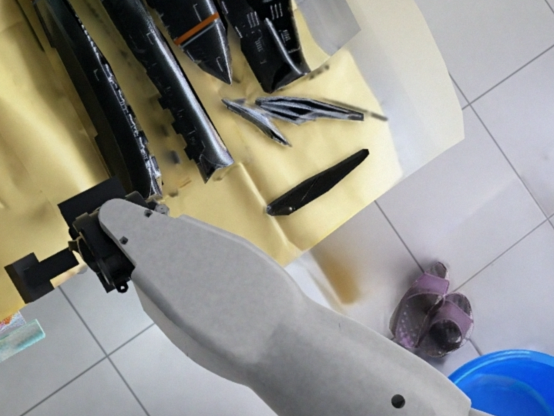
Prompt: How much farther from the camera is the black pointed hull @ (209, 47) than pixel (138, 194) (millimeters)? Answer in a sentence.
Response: That's about 296 mm.

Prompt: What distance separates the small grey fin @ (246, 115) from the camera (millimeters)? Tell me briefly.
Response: Maybe 957 mm.

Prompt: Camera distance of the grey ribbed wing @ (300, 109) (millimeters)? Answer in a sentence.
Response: The camera is 979 mm from the grey ribbed wing @ (300, 109).

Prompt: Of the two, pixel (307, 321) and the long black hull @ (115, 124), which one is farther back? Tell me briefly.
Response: The long black hull @ (115, 124), by depth.

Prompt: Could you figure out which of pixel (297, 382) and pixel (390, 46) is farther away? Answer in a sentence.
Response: Pixel (390, 46) sits farther back.

